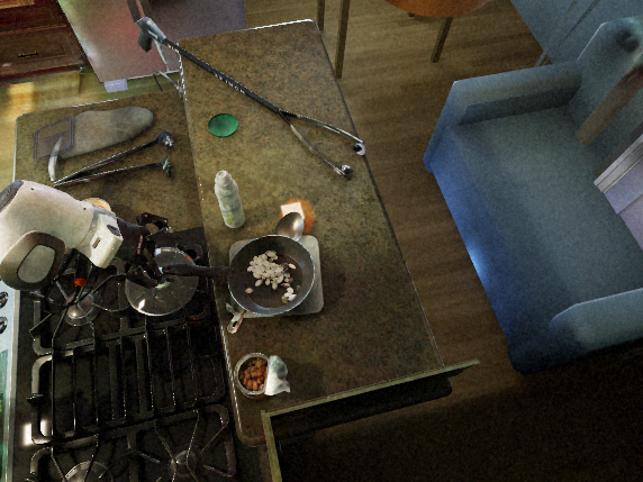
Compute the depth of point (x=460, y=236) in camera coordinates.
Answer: 2.42 meters
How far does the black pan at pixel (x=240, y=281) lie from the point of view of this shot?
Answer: 1.07 meters
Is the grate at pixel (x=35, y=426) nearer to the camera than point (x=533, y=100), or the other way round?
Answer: the grate at pixel (x=35, y=426)
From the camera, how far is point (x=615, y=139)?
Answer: 2.03 meters
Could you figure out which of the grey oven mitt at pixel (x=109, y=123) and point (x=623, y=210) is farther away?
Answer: point (x=623, y=210)
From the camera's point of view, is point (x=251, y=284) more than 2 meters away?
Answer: no
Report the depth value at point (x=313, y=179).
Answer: 1.23 meters
